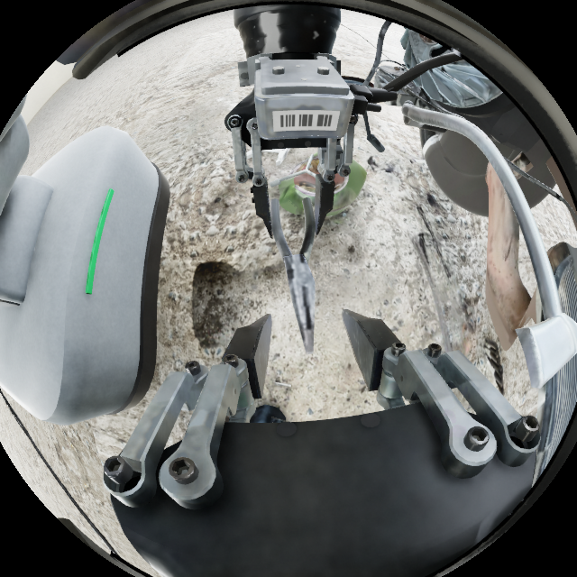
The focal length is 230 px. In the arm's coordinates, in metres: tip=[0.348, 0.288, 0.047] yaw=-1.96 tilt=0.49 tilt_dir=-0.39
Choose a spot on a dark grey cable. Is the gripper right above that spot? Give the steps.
Dark grey cable: at (379, 58)
Where the gripper would land: (305, 318)
Error right in the picture: about 0.152 m
Error up in the picture: about 0.373 m
Picture right, in the arm's axes = (cos(yaw), sin(yaw)) = (cos(-1.96), sin(-1.96)) = (-0.379, -0.925)
Picture up, in the arm's axes = (-sin(yaw), cos(yaw)) = (0.925, -0.379)
Move = error right * picture right + error up * picture up = 0.152 * (-0.379, -0.925) + 0.373 * (0.925, -0.379) = (0.287, -0.282) m
Goal = tip + move = (0.348, 0.288) + (0.287, -0.282) = (0.635, 0.006) m
Distance to move = sqrt(0.287^2 + (-0.282)^2) = 0.402 m
Lined up (within 0.02 m)? 0.402 >= 0.02, so no
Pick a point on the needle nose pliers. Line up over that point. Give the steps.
Needle nose pliers: at (297, 265)
Where the gripper would land: (305, 318)
Error right in the picture: about -0.004 m
Error up in the picture: about 0.044 m
Picture right, in the arm's axes = (cos(yaw), sin(yaw)) = (cos(-1.96), sin(-1.96)) = (-0.379, -0.925)
Picture up, in the arm's axes = (-sin(yaw), cos(yaw)) = (0.925, -0.379)
Move = error right * picture right + error up * picture up = -0.004 * (-0.379, -0.925) + 0.044 * (0.925, -0.379) = (0.042, -0.013) m
Goal = tip + move = (0.348, 0.288) + (0.042, -0.013) = (0.390, 0.275) m
Distance to move = sqrt(0.042^2 + (-0.013)^2) = 0.044 m
Lined up already (within 0.02 m)? 0.044 >= 0.02, so no
